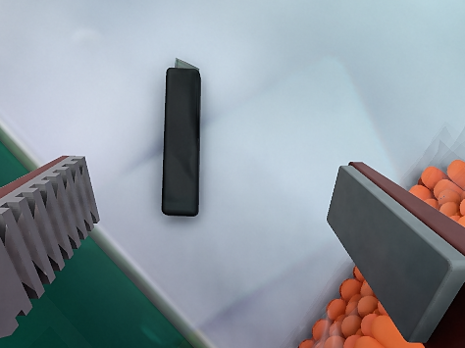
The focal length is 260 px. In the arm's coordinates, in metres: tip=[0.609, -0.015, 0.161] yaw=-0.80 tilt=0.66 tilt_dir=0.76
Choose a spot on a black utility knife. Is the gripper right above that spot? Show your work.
Black utility knife: pixel (182, 178)
Going straight down, the gripper lands at: (215, 222)
Gap right in the image ~ -0.022 m
Gap up in the image ~ 0.027 m
Image right, in the arm's axes = (cos(yaw), sin(yaw)) = (cos(-0.80), sin(-0.80)) = (0.697, -0.717)
Image up, in the arm's axes = (-sin(yaw), cos(yaw)) = (0.717, 0.697)
Move = gap right * image right + gap up * image up = -0.022 * (0.697, -0.717) + 0.027 * (0.717, 0.697) = (0.004, 0.035) m
Goal = tip + move = (0.609, -0.015) + (0.004, 0.035) = (0.613, 0.020) m
Distance to move = sqrt(0.004**2 + 0.035**2) = 0.035 m
Lined up (within 0.02 m)? 0.035 >= 0.02, so no
